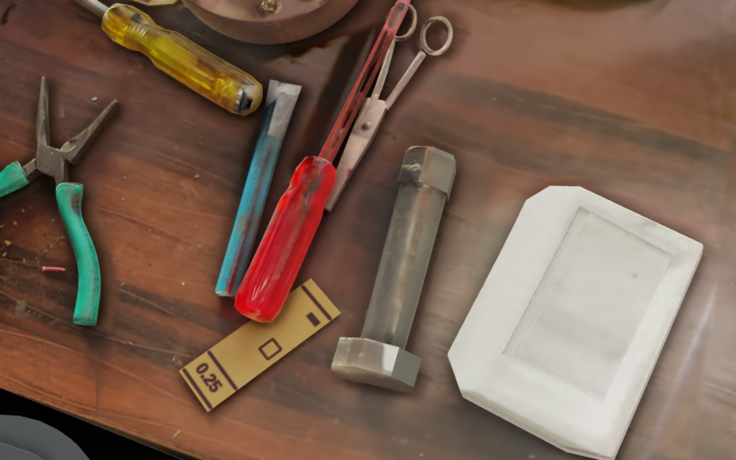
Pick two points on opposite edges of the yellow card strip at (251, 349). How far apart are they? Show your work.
Actual size ≈ 9.9 cm
Edge pixels: (193, 391), (326, 296)
Size in the image = sqrt((326 - 193)^2 + (391 - 296)^2) = 163 px
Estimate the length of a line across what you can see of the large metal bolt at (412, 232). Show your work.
Actual size ≈ 14.8 cm
Edge pixels: (370, 384), (436, 148)
Size in the image = sqrt((436 - 370)^2 + (384 - 148)^2) = 245 px
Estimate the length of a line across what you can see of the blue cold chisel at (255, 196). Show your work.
Actual size ≈ 14.3 cm
Edge pixels: (229, 298), (285, 82)
Size in the image = sqrt((285 - 229)^2 + (298 - 82)^2) = 223 px
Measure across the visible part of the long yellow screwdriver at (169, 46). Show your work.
Actual size ≈ 2.6 cm
Edge pixels: (157, 67), (178, 32)
Size in the image = sqrt((178 - 157)^2 + (67 - 32)^2) = 41 px
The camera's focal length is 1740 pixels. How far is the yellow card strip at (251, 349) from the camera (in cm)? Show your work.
Depth = focal length * actual size / size in the image = 1740 * 9.9 / 163 = 105.7 cm
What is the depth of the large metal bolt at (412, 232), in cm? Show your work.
Depth = focal length * actual size / size in the image = 1740 * 14.8 / 245 = 105.1 cm
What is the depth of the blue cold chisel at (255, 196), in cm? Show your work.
Depth = focal length * actual size / size in the image = 1740 * 14.3 / 223 = 111.6 cm
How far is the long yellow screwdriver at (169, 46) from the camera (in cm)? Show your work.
Depth = focal length * actual size / size in the image = 1740 * 2.6 / 41 = 110.3 cm
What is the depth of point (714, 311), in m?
1.027
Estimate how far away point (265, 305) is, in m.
1.037
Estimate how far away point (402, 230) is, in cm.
103.2
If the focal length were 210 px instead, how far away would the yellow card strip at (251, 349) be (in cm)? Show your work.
Depth = focal length * actual size / size in the image = 210 * 9.9 / 163 = 12.8 cm
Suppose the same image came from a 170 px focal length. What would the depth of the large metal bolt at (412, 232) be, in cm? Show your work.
Depth = focal length * actual size / size in the image = 170 * 14.8 / 245 = 10.3 cm
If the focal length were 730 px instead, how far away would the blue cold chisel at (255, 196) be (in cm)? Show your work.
Depth = focal length * actual size / size in the image = 730 * 14.3 / 223 = 46.8 cm
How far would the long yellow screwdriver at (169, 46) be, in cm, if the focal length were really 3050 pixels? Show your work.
Depth = focal length * actual size / size in the image = 3050 * 2.6 / 41 = 193.4 cm
